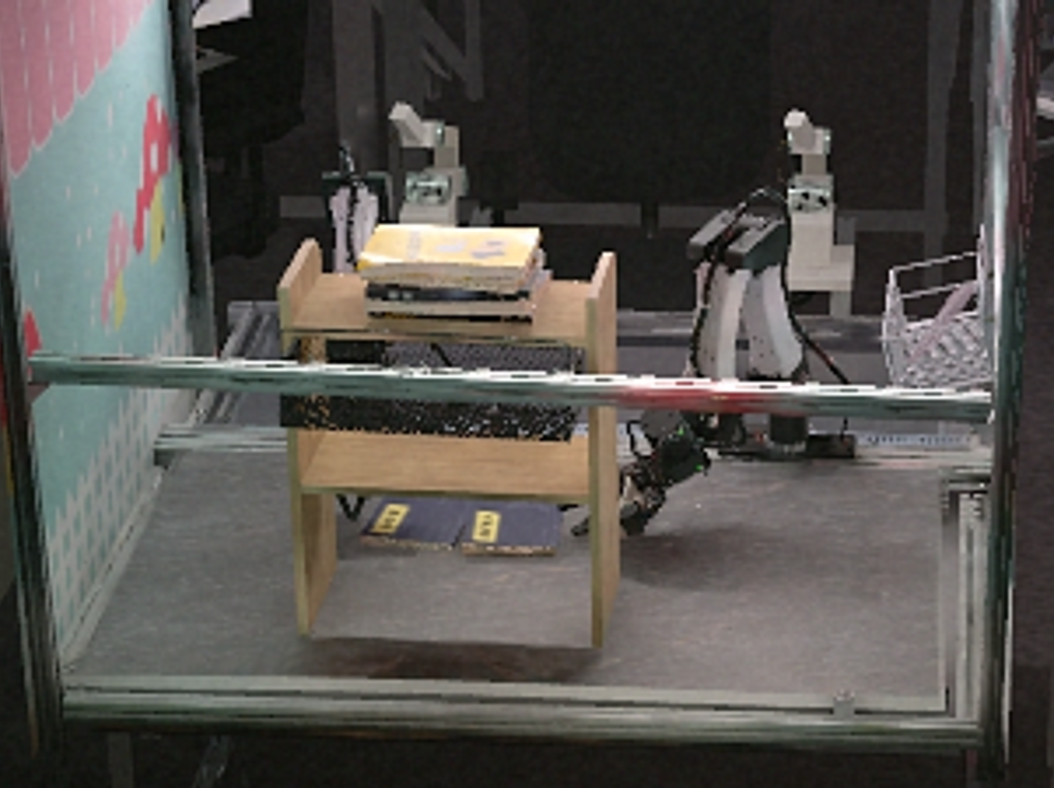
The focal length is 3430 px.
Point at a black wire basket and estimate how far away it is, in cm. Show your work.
Location: (393, 422)
Endpoints: (280, 409), (573, 424)
Span in pixels = √((573 - 280)² + (424 - 409)²) = 293 px
Actual span ≈ 36.1 cm
Depth = focal length · actual span / span in pixels = 3430 · 36.1 / 293 = 422.6 cm
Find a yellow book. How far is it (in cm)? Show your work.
Location: (393, 253)
Endpoints: (364, 251), (535, 255)
Span in pixels = √((535 - 364)² + (255 - 251)²) = 171 px
Actual span ≈ 21.5 cm
Depth = focal length · actual span / span in pixels = 3430 · 21.5 / 171 = 431.3 cm
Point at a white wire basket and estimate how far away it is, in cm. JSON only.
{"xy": [901, 341], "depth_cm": 454.2}
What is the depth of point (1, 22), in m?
4.118
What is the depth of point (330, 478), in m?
4.403
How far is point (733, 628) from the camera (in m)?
4.503
